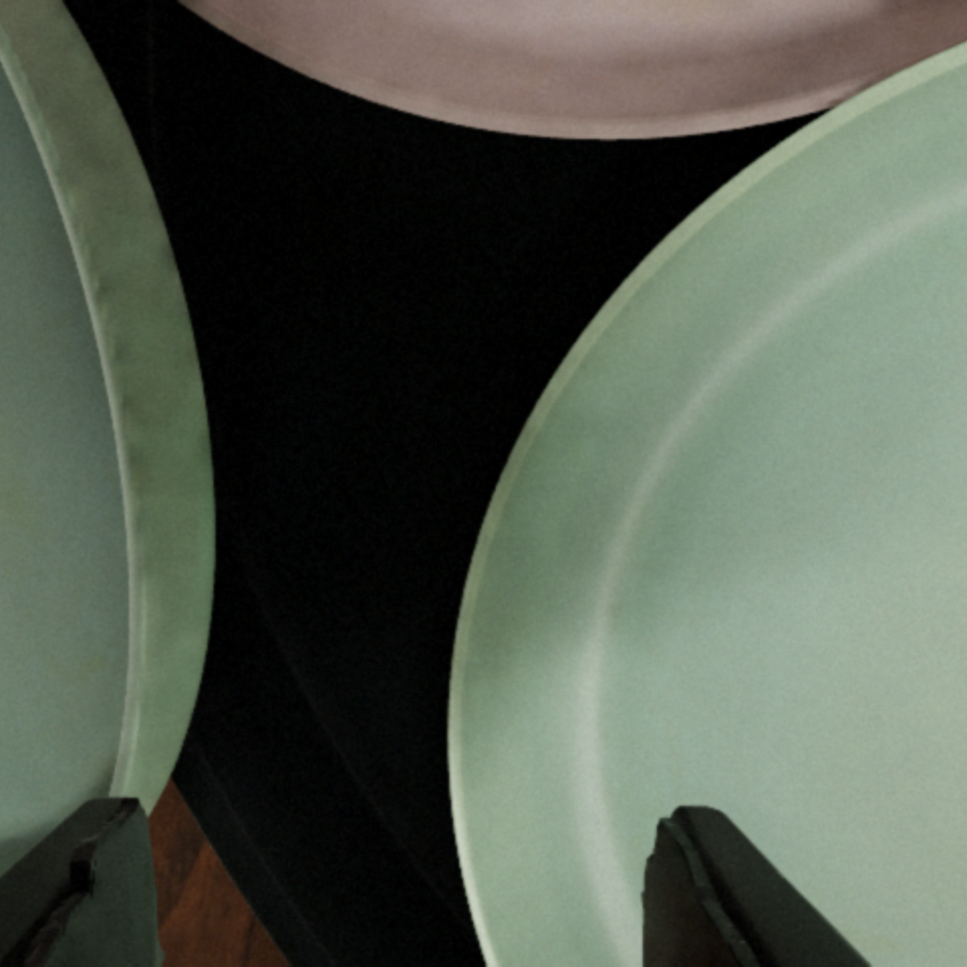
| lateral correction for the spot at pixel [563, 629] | Right. |
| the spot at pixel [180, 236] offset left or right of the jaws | 38 millimetres to the left. |
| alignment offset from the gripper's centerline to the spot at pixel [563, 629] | 18 millimetres to the right, 37 millimetres down. |
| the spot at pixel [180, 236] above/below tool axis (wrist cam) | 3 millimetres up. |
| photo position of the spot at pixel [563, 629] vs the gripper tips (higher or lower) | Higher. |
